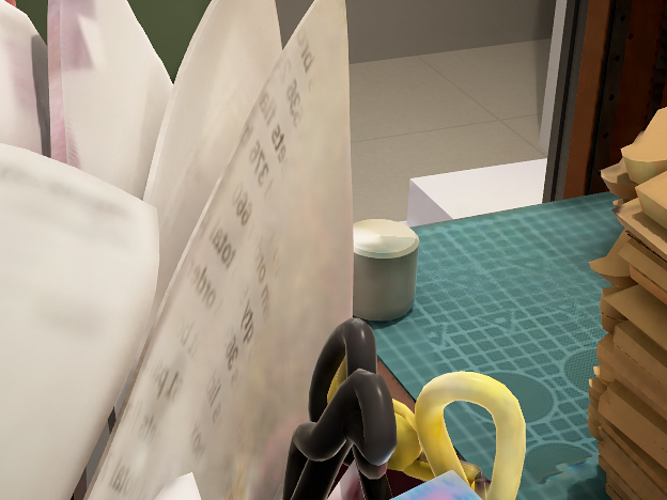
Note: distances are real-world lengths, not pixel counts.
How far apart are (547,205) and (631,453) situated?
312 mm

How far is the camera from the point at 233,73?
1.234 feet

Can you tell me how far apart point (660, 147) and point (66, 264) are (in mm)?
289

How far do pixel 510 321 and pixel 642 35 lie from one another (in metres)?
0.708

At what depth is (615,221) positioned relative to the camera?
817 mm

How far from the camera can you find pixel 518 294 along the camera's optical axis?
740mm

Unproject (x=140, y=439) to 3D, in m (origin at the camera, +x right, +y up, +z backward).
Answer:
(-0.040, -0.039, -0.286)

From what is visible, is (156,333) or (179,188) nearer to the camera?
(156,333)

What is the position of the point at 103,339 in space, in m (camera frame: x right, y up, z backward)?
(-0.047, -0.018, -0.284)

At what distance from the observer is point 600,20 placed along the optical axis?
1.295 m

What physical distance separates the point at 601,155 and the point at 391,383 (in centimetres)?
73.6

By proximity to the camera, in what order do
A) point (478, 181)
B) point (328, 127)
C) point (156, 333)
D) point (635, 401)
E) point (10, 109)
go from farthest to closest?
point (478, 181) > point (635, 401) > point (328, 127) > point (10, 109) > point (156, 333)

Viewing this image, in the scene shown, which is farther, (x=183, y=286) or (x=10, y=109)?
(x=10, y=109)

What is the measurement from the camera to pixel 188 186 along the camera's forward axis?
34.3 centimetres

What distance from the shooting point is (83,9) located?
0.355 meters

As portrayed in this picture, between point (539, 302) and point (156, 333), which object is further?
point (539, 302)

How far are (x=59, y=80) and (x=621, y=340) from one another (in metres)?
0.270

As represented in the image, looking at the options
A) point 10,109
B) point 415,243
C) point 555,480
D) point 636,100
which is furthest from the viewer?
point 636,100

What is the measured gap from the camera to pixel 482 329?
27.86 inches

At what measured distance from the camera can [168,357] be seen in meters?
0.297

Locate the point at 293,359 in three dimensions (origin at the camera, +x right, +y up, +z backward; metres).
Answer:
(-0.012, -0.033, -0.414)

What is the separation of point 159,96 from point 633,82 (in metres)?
1.068

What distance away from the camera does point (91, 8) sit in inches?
14.13
